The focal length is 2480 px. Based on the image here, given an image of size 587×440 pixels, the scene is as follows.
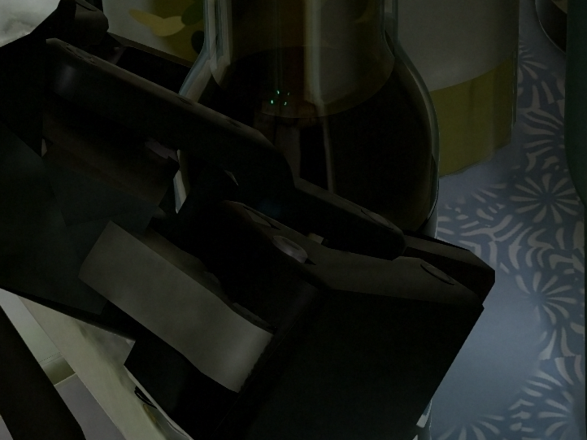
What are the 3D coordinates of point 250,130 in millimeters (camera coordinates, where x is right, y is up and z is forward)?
(-6, 13, 366)

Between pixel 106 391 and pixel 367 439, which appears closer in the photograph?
pixel 367 439

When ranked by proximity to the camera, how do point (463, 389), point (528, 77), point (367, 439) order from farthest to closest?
point (528, 77), point (463, 389), point (367, 439)

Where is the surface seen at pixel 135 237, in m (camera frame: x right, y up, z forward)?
(-0.021, -0.002, 0.326)

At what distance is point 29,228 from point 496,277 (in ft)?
0.700

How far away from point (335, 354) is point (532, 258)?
7.99 inches

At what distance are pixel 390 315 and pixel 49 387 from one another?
0.088 m

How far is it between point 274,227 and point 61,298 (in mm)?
30

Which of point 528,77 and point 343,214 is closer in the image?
point 343,214

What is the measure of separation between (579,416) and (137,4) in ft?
0.392

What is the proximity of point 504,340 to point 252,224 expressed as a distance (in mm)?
193

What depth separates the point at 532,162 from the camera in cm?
54.7

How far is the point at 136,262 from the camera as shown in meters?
0.325

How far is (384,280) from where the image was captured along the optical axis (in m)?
0.337

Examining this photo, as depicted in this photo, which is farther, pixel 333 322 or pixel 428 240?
pixel 428 240

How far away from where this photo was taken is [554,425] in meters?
0.491

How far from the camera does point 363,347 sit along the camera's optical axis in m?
0.334

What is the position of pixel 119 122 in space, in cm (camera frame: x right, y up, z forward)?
(-2.4, 1.4, 34.7)

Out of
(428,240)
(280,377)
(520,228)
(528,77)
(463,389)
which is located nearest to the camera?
(280,377)

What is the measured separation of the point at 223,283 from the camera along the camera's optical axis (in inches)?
12.63

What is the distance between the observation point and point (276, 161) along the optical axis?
0.360m

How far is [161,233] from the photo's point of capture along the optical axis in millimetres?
360

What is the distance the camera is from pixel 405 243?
377 mm
